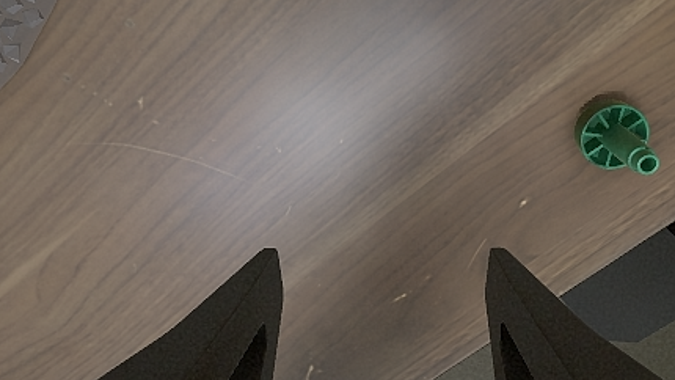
Query: Based on this wrist cam shot, is the green toy at (600, 134) left of where the TCP is now? Answer yes or no.
Result: no
Query: From the jaws, how far left or right is pixel (468, 252)? Answer in a sentence.
Result: The off-center distance of pixel (468, 252) from the gripper centerline is 46 millimeters to the right.
Query: Determine if the end effector, advanced 230 millimeters along its pointing direction, would still be short of pixel (468, 252). Answer yes or no.
Result: no
Query: How far across, left or right, is pixel (548, 151) from the jaws? Answer in a sentence.
Result: Relative to the jaws, the side-to-side position of pixel (548, 151) is 86 millimeters to the right.
Query: In this image, how far are the gripper's fingertips from pixel (244, 247)? Answer in a sentence.
Result: Pixel (244, 247) is located 203 millimeters from the end effector's fingertips.
